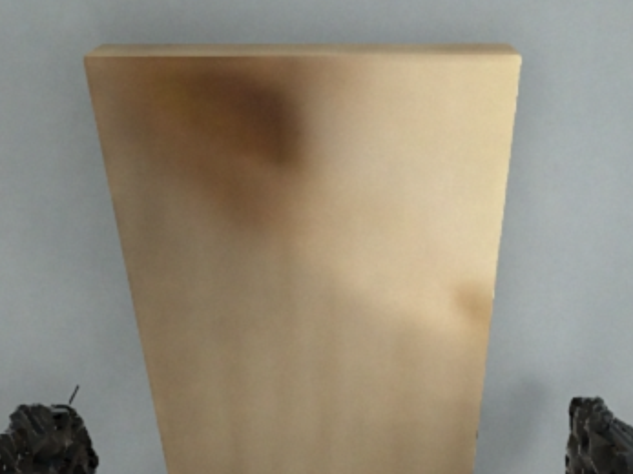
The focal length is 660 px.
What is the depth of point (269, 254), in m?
0.082
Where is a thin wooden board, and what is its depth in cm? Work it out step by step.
Location: (252, 276)
Opposite edges: (137, 326), (490, 326)
Size in pixels = 490 − 137 = 353 px
Real size ≈ 4.7 cm
Depth = focal length × real size / size in pixels = 660 × 4.7 / 353 = 8.8 cm
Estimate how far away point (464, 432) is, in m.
0.097
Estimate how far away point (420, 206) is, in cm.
7.9
